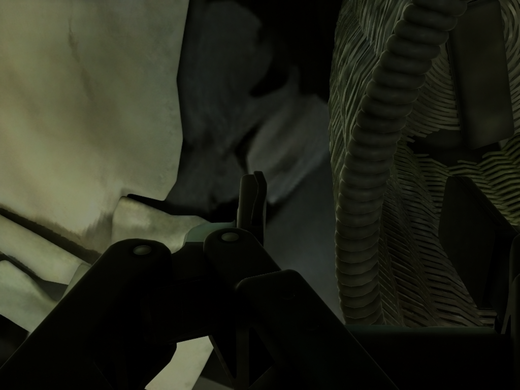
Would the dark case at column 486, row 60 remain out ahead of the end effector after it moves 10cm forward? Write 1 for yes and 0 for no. 1
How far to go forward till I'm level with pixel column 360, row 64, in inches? 1.0in.
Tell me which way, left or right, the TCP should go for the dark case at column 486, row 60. Right.
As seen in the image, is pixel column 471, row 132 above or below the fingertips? Above.
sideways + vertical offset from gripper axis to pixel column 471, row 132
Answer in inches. Right 4.9in, down 2.2in.
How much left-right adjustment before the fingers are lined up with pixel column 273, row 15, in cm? Left 2.0cm.
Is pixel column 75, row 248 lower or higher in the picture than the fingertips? Lower.
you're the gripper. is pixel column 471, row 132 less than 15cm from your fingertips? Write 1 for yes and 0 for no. 0
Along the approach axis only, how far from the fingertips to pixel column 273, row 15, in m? 0.203m.
